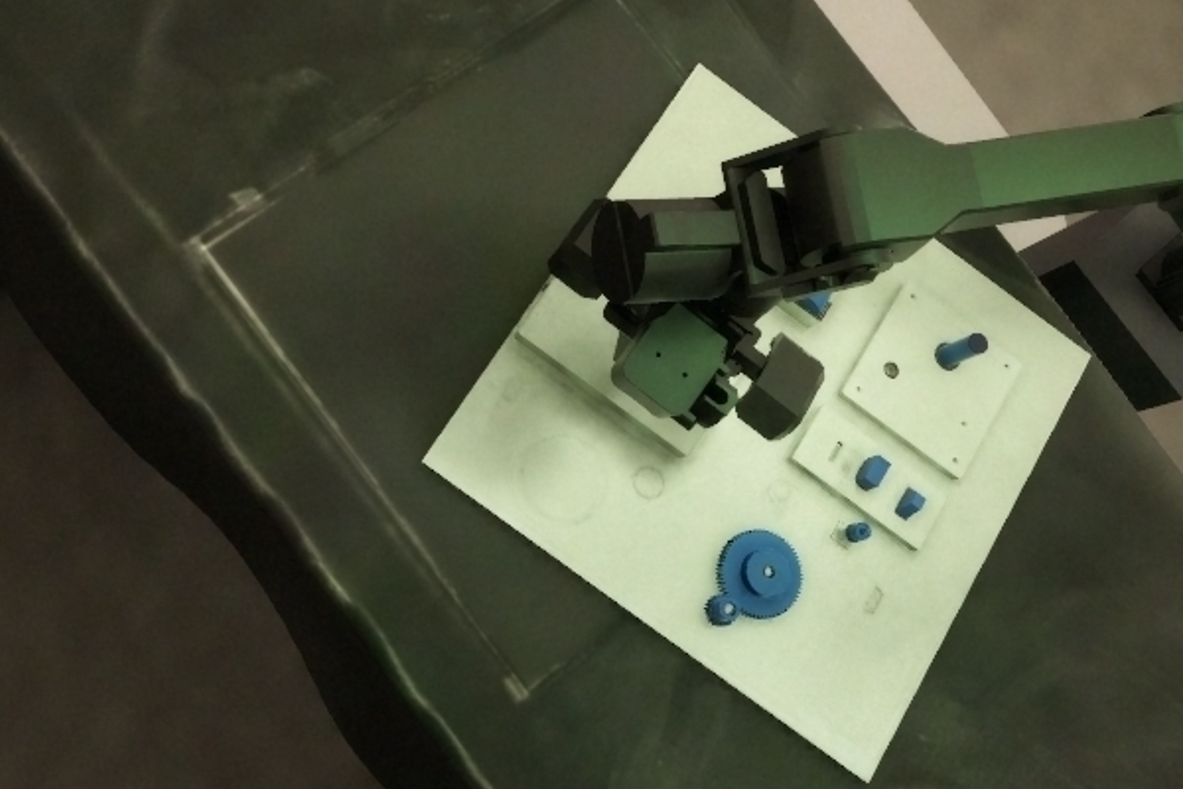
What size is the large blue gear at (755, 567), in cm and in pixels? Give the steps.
Real size ≈ 6.2 cm
Endpoints: (739, 534), (779, 615)
Size in the image = sqrt((779 - 739)^2 + (615 - 534)^2) = 90 px
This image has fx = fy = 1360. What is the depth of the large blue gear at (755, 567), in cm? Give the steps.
Distance = focal length * real size / size in the image = 1360 * 6.2 / 90 = 93.7 cm
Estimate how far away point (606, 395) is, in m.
0.957
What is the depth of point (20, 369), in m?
1.625
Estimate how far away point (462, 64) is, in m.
1.014
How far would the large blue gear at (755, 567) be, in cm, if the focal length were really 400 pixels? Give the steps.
Distance = focal length * real size / size in the image = 400 * 6.2 / 90 = 27.6 cm
